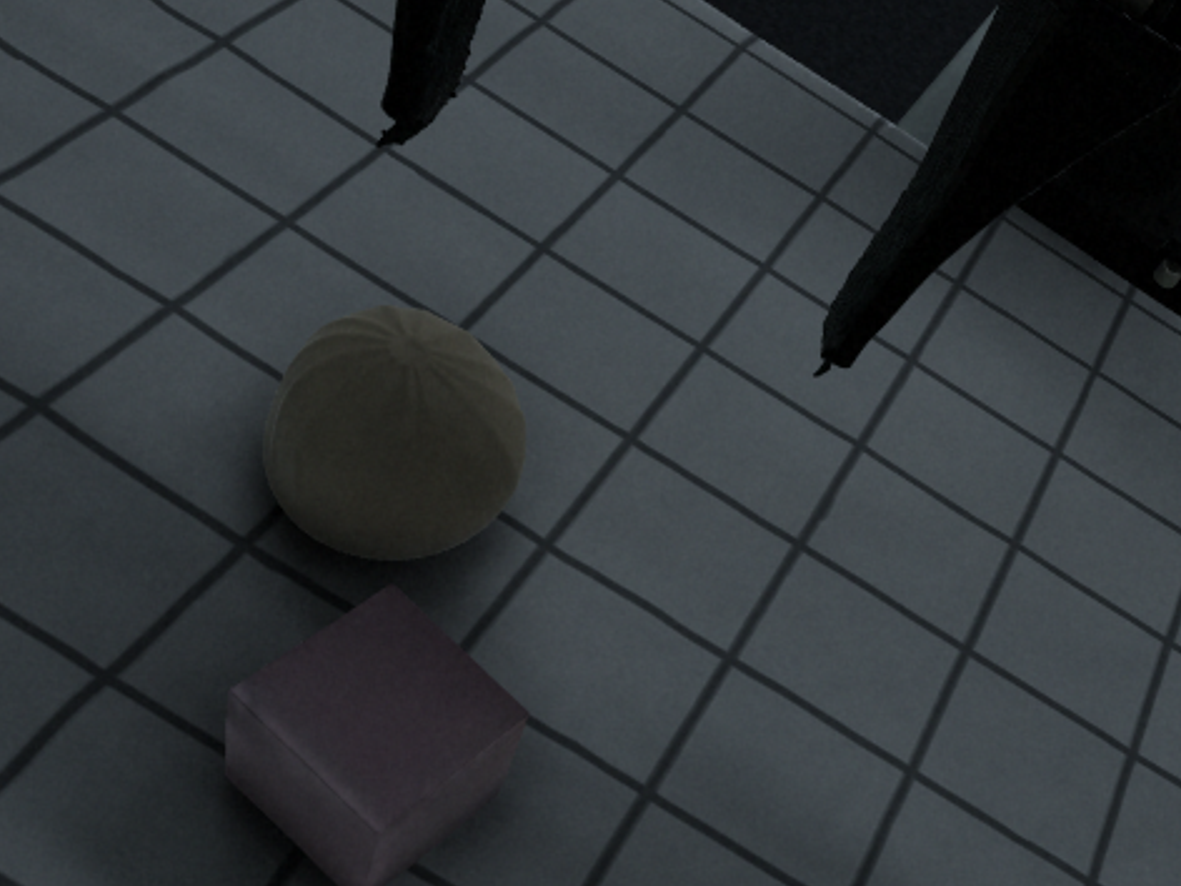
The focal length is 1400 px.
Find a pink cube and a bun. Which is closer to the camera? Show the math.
Pink cube: at (321, 754), depth: about 22.8 cm
Bun: at (384, 406), depth: about 26.6 cm
Comparison: 22.8 < 26.6
Closer: pink cube
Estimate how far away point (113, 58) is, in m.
0.337
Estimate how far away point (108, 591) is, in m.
0.264
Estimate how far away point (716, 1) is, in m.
1.775
